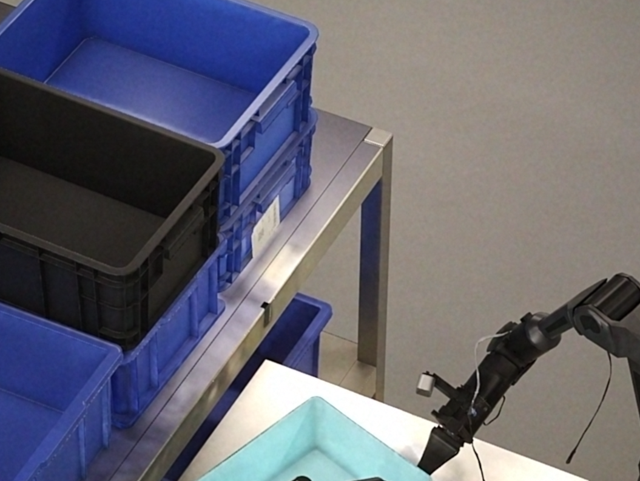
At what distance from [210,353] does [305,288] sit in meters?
1.412

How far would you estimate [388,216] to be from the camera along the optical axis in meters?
4.900

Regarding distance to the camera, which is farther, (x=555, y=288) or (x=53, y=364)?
(x=555, y=288)

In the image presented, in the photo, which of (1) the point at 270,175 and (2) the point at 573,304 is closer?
(2) the point at 573,304

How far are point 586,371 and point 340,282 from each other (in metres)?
0.529

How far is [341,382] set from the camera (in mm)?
5082

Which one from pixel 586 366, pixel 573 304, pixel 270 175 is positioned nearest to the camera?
pixel 573 304

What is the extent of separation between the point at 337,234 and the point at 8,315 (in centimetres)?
66.7

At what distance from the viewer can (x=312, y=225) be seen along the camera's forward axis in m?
4.626

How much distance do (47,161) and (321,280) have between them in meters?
1.461

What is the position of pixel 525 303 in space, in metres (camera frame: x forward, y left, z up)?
(5.797, -0.402, -0.124)

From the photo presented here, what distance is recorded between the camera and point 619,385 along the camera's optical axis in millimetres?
5637

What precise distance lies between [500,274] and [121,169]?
63.73 inches

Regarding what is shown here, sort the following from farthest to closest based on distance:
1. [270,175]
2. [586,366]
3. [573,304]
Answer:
[586,366], [270,175], [573,304]

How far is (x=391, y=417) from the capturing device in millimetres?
4471

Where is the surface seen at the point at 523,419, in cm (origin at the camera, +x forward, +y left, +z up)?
(557.1, -38.3, -33.7)

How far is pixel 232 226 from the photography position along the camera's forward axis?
442.0 cm

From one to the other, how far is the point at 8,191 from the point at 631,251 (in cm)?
182.8

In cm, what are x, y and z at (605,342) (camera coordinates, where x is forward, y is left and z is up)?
(411.4, -39.7, -14.1)

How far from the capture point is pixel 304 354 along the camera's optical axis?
490.7 centimetres

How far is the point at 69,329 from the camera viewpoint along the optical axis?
165.81 inches

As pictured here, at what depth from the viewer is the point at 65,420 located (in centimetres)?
408.4

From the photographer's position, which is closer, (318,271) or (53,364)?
(53,364)
